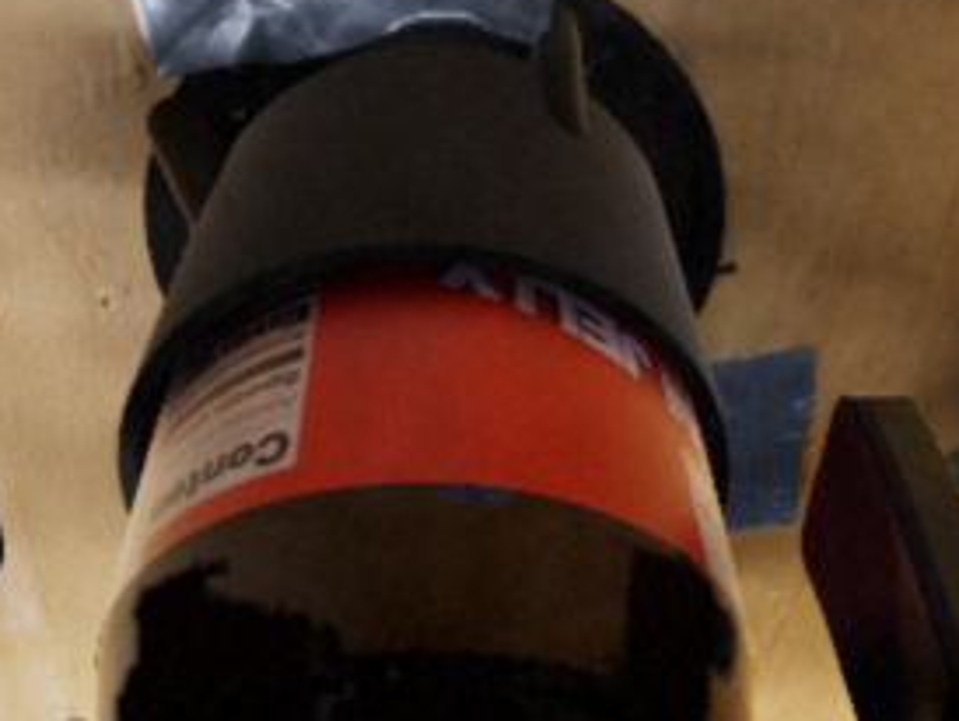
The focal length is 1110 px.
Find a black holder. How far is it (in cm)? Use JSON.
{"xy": [334, 117], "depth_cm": 15.0}
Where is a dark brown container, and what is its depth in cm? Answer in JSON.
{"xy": [379, 572], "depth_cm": 8.7}
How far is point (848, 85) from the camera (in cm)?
18.0
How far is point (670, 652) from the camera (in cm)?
8.9
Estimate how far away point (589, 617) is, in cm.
8.7
